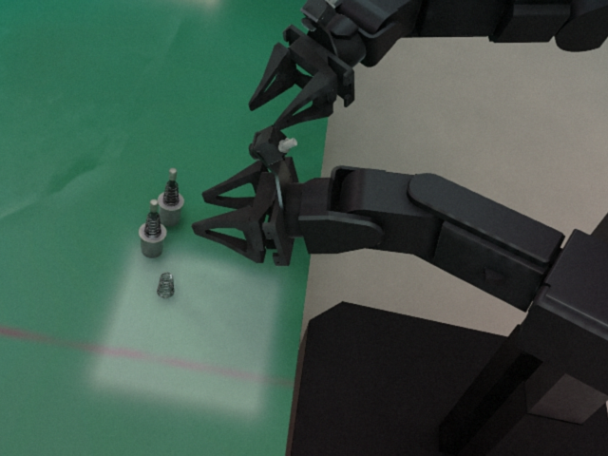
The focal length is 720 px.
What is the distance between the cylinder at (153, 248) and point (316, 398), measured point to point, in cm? Just about 60.9 cm.
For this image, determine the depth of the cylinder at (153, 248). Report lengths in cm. Maybe 79.9 cm.
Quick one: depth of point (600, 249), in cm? It's roughly 63.7 cm from the lens.
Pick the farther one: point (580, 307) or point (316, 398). That would be point (316, 398).
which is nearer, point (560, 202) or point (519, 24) That's point (519, 24).
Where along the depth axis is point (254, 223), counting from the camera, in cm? Depth: 69.7 cm.
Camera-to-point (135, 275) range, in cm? Somewhere near 79.5 cm.
